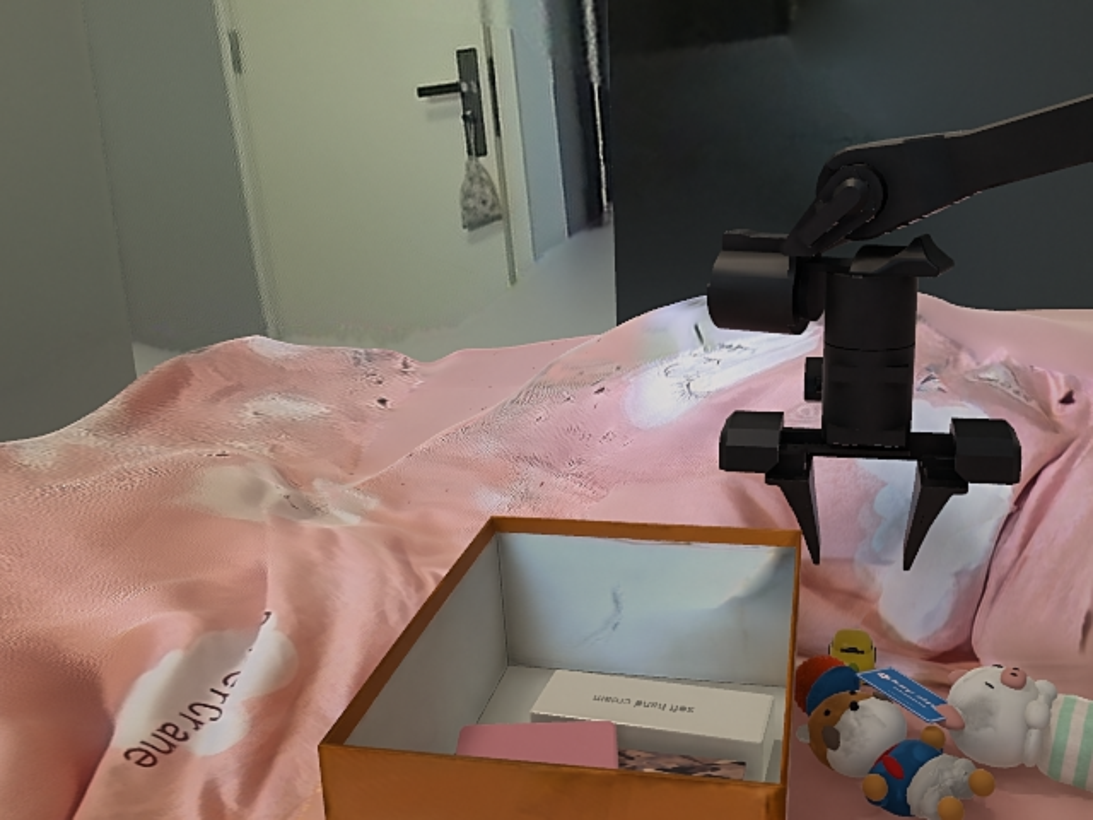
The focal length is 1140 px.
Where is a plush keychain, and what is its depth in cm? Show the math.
Position in the image: (841, 732)
Edges: (819, 678), (966, 799)
Apparent span = sqrt((966 - 819)^2 + (799 - 678)^2) = 190 px
Actual span: about 10.5 cm
Distance = focal length * actual span / apparent span = 1140 * 10.5 / 190 = 63.0 cm
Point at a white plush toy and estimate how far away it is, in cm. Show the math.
Position in the image: (1020, 732)
Edges: (1009, 766), (1032, 680)
Apparent span = sqrt((1032 - 1009)^2 + (766 - 680)^2) = 89 px
Actual span: about 5.3 cm
Distance = focal length * actual span / apparent span = 1140 * 5.3 / 89 = 67.9 cm
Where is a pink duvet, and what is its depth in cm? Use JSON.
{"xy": [468, 433], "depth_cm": 121.7}
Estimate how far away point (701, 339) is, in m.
1.031
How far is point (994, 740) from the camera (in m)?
0.643
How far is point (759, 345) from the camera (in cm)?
100.2
